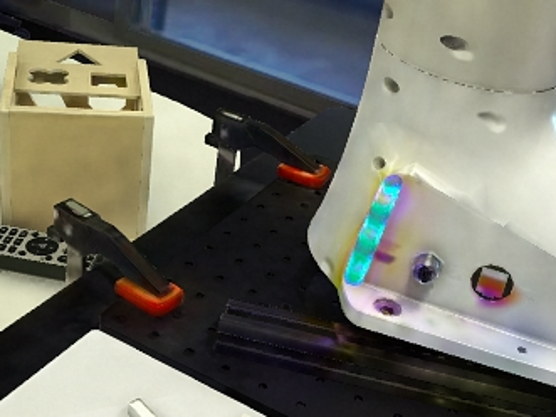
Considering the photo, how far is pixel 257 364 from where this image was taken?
20.62 inches

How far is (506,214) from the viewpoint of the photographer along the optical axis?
46.7 centimetres

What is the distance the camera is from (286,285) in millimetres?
598

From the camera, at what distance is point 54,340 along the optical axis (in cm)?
53.2

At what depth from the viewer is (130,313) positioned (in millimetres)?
548

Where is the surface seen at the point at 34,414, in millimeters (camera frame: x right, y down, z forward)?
(-130, 110, 467)

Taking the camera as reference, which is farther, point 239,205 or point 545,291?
point 239,205

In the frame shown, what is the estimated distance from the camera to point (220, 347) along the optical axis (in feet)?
1.717

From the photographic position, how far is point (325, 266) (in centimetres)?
53.4

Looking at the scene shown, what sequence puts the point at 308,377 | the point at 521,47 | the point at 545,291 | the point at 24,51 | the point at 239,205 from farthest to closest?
1. the point at 24,51
2. the point at 239,205
3. the point at 308,377
4. the point at 545,291
5. the point at 521,47

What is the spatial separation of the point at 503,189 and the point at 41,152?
49.4 centimetres

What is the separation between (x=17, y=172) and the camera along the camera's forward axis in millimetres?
826

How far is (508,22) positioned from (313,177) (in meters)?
0.301

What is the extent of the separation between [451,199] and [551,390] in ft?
0.432

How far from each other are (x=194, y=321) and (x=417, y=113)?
194 mm

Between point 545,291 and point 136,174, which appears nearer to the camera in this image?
point 545,291

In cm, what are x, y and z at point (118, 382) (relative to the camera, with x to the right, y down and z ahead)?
(-9.1, 9.9, 49.7)
